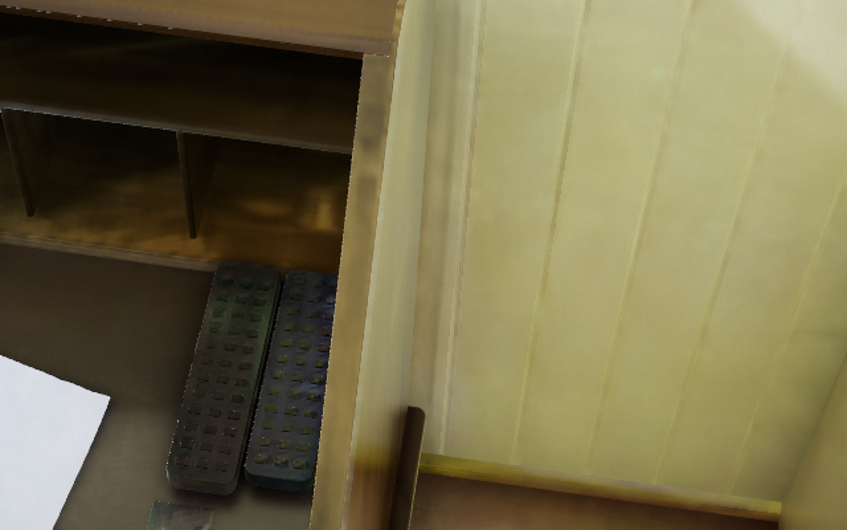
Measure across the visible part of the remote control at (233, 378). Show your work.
Real span ≈ 4.8 cm
Edge pixels: (190, 369), (259, 384)
Span in pixels = √((259 − 190)² + (384 − 369)²) = 71 px
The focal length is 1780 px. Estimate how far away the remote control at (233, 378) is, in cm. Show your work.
Distance from the camera = focal length × real span ÷ span in pixels = 1780 × 4.8 ÷ 71 = 120.3 cm
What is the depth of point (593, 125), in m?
1.558
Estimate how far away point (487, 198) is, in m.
1.666
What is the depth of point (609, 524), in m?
2.064
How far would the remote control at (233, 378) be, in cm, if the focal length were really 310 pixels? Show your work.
Distance from the camera = focal length × real span ÷ span in pixels = 310 × 4.8 ÷ 71 = 21.0 cm
